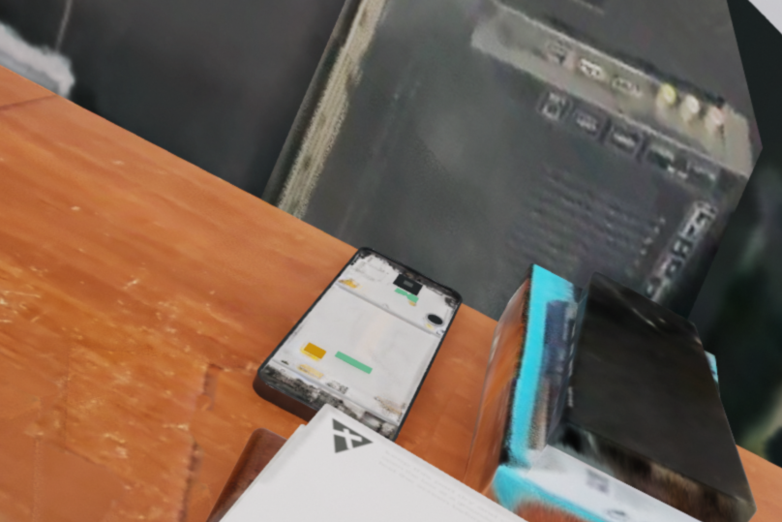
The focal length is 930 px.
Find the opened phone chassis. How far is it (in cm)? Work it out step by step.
Position in the image: (374, 318)
Endpoints: (301, 315), (425, 377)
Span in the image = √((425 − 301)² + (377 − 315)²) = 139 px
Real span ≈ 6.6 cm
Depth = focal length × real span ÷ span in the image = 930 × 6.6 ÷ 139 = 44.2 cm
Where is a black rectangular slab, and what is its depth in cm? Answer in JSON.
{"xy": [662, 395], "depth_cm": 40.3}
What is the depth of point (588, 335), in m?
0.422
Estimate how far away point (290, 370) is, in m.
0.403
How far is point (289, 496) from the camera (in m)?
0.268
